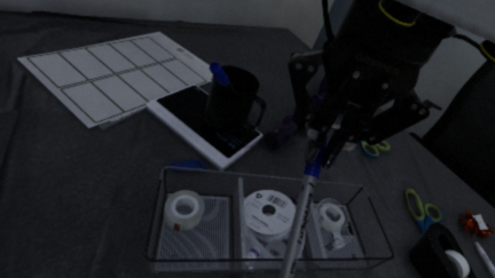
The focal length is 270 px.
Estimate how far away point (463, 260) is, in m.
0.421
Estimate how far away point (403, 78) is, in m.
0.222
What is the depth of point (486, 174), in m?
1.235
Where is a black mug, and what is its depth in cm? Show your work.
Position in the image: (218, 113)
Endpoints: (231, 133), (244, 68)
Span in pixels = sqrt((244 - 231)^2 + (133 - 68)^2) = 66 px
True span: about 12.2 cm
Depth = focal length * true span / span in pixels = 270 * 12.2 / 66 = 49.9 cm
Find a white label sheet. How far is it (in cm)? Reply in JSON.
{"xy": [139, 79], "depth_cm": 55.9}
